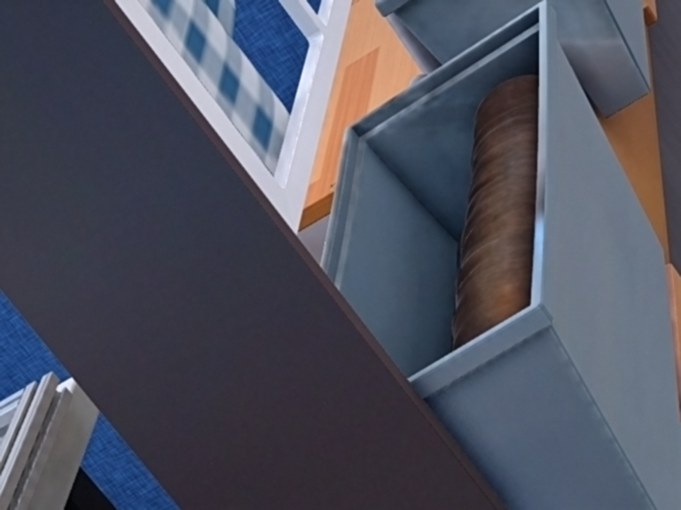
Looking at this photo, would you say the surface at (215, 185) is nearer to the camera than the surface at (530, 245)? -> Yep
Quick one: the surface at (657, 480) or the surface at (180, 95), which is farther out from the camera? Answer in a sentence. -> In this photo, of the surface at (180, 95) and the surface at (657, 480), the more distant one is the surface at (657, 480).
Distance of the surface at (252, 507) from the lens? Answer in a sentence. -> Looking through the camera, the surface at (252, 507) is about 0.666 metres away.
